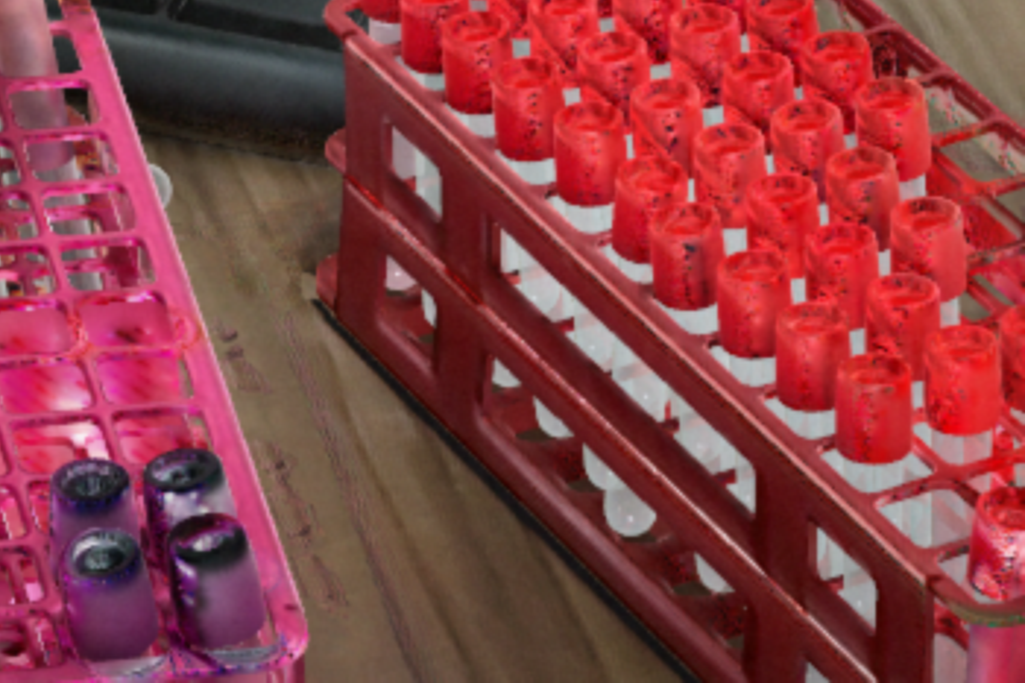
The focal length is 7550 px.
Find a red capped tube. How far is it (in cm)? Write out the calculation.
Location: (885, 408)
Endpoints: (835, 422), (912, 422)
Apparent size = 912 - 835 = 77 px
True size ≈ 1.4 cm
Distance from the camera = focal length × true size / apparent size = 7550 × 1.4 / 77 = 137.3 cm
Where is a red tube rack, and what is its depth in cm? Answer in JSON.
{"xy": [727, 540], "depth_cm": 145.0}
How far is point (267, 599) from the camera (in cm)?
137.4
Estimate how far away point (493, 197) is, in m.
1.50
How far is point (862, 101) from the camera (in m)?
1.49
